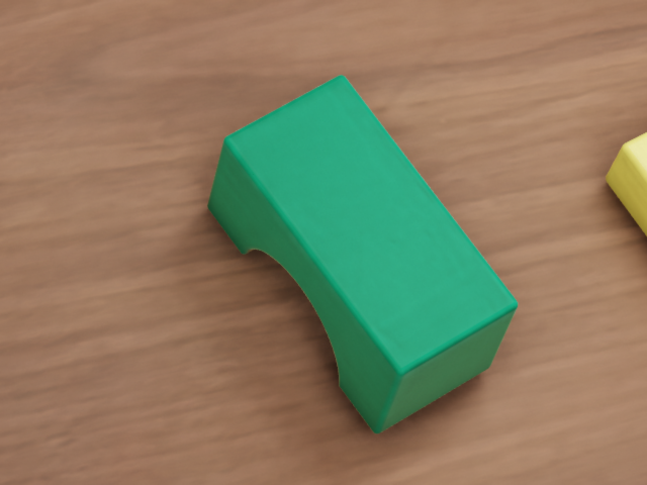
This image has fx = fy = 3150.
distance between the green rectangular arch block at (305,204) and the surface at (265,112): 0.048 m
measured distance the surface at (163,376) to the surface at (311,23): 0.090 m
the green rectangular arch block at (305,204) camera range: 0.607 m
